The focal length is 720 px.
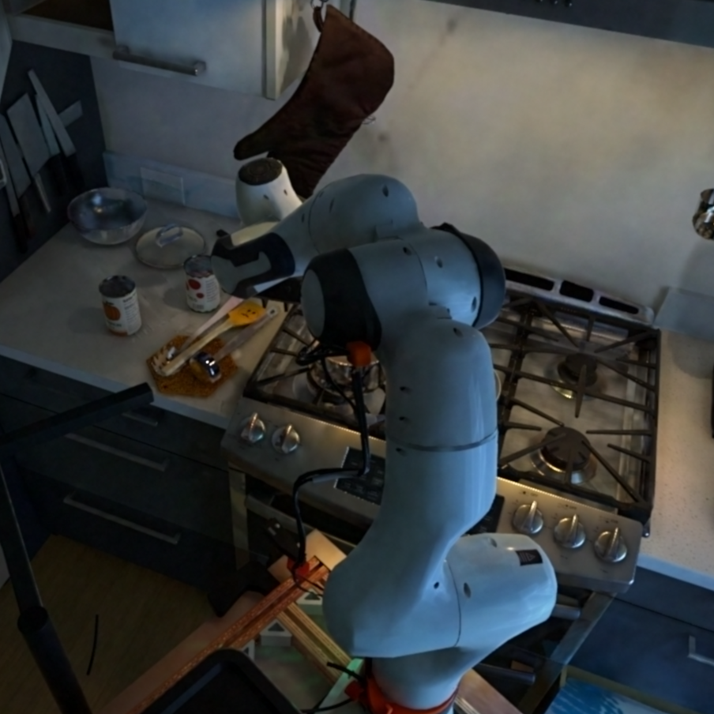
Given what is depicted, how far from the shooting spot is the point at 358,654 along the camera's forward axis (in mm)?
732

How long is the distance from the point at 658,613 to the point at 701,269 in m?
0.725

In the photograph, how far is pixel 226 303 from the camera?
5.342ft

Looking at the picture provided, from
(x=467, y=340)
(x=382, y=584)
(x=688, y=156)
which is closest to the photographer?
(x=467, y=340)

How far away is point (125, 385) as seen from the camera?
1.446 metres

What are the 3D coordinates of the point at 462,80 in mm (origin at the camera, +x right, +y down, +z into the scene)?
(213, -564, 1501)

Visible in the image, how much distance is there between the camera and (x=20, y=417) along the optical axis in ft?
5.625

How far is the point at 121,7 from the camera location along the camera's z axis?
126.4cm

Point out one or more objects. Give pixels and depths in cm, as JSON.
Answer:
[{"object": "dark brown oven mitt", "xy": [356, 75], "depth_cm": 122.5}, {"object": "pot lid", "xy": [182, 241], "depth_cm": 176.7}, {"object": "yellow spatula", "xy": [247, 313], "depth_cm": 161.4}]

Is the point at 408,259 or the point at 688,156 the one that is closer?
the point at 408,259

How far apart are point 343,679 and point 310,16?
3.721 feet

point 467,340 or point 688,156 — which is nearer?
point 467,340

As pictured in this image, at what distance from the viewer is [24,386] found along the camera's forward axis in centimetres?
161.5

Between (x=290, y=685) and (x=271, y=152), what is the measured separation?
91.6 cm

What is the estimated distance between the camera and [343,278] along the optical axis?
0.693 metres

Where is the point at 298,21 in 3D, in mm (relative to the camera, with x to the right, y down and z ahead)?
(-106, -595, 1284)

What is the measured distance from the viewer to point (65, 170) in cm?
175.6

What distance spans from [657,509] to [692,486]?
0.097 metres
